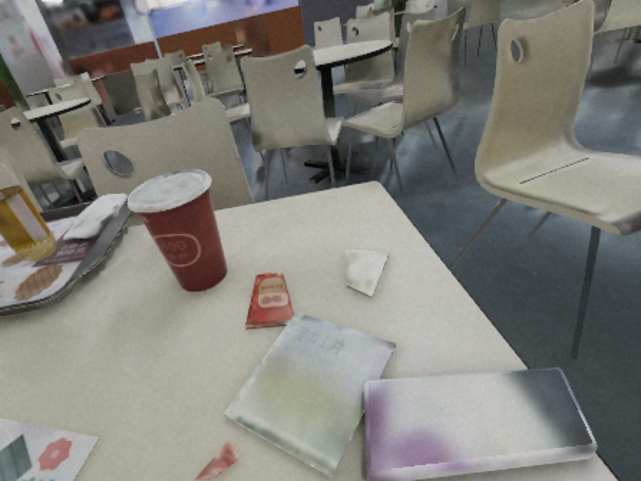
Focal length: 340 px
- which is nearer, the small white tissue seen at (367, 274) or the flat square packet seen at (316, 368)
- The flat square packet
- Estimate depth: pixel (638, 221).
- 93.2cm
- Compute the depth of the red paper cup seen at (195, 254) in camera coordinates.
- 35.8cm
